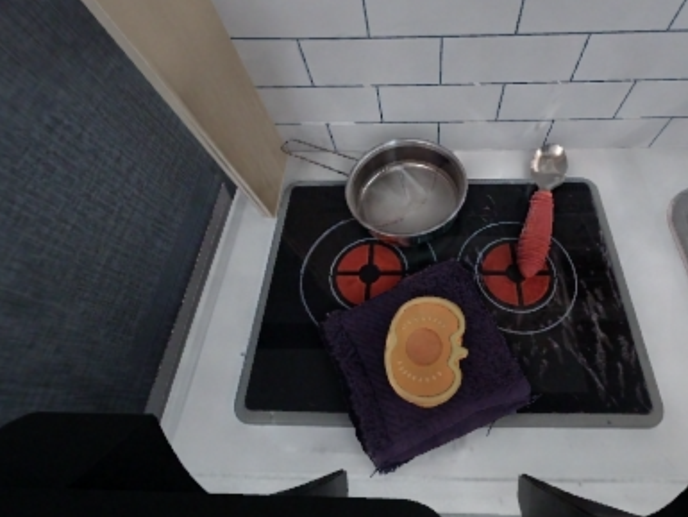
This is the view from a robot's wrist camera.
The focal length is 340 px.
Query: What distance separates the orange pumpkin at (410, 351) from the camera?
(1) 69.6 centimeters (2) 19.8 centimeters (3) 37.1 centimeters (4) 130.6 centimeters
Result: 2
Query: What distance separates the silver pot at (404, 213) from the camera?
(1) 28.0 centimeters (2) 14.5 centimeters
Result: 1
Query: What distance separates the point at (674, 482) from the camera?
(1) 10.3 centimeters (2) 6.3 centimeters (3) 16.7 centimeters (4) 27.0 centimeters
Result: 3
